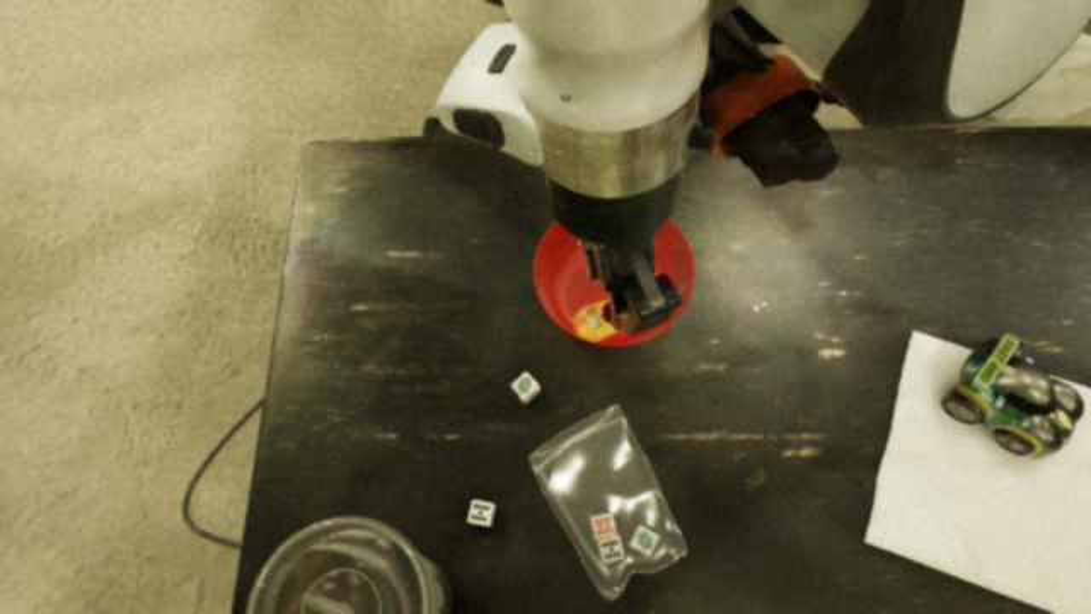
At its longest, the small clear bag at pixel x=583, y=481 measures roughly 113 mm.
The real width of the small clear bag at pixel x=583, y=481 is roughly 74 mm.
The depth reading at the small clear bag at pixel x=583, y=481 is 489 mm.
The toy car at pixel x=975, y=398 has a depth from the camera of 478 mm.
